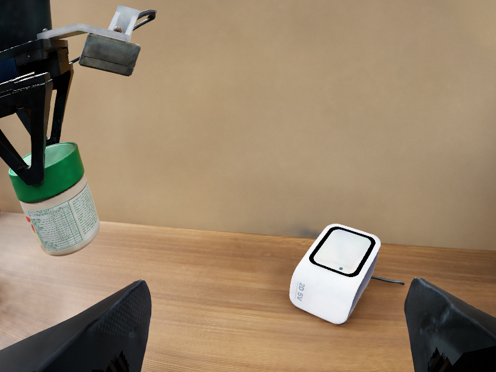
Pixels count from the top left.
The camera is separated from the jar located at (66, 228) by twenty-two centimetres.
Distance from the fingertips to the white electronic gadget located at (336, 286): twenty-nine centimetres.
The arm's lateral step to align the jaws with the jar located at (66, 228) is seventeen centimetres left.
